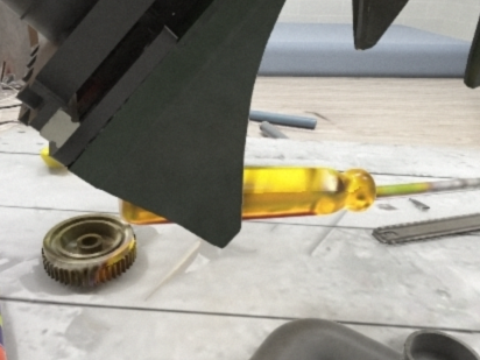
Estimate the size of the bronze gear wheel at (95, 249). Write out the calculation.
Actual span ~ 5.5 cm
Opposite edges: (41, 249), (136, 249)
Span in pixels = 136 - 41 = 95 px
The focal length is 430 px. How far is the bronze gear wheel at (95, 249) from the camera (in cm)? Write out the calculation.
Depth = focal length * actual span / span in pixels = 430 * 5.5 / 95 = 24.9 cm
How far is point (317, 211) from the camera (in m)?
0.194
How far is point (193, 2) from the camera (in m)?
0.127
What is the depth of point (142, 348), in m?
0.207
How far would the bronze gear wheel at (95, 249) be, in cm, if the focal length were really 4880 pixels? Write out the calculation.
Depth = focal length * actual span / span in pixels = 4880 * 5.5 / 95 = 282.5 cm
